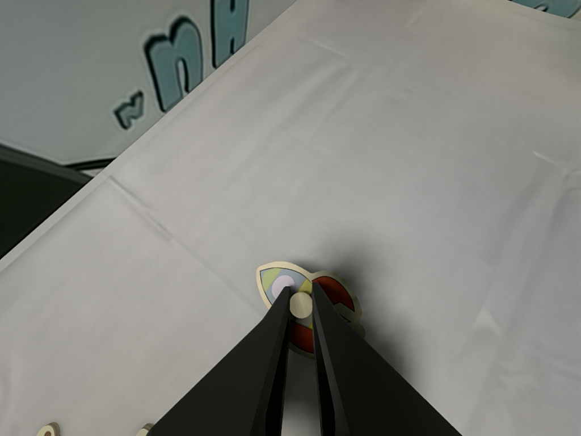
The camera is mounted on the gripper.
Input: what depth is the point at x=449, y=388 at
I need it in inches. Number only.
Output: 5.6
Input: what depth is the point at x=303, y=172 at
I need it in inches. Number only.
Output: 7.8
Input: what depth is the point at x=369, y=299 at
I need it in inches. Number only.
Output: 6.3
